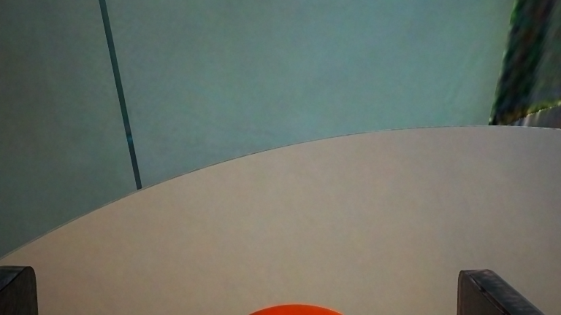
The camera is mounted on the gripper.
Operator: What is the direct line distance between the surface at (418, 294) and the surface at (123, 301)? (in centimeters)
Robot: Roughly 18.0 cm in a straight line.
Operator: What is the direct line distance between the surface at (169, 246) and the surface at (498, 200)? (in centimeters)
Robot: Roughly 23.3 cm in a straight line.
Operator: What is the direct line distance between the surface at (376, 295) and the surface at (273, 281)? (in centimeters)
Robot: Roughly 6.4 cm in a straight line.
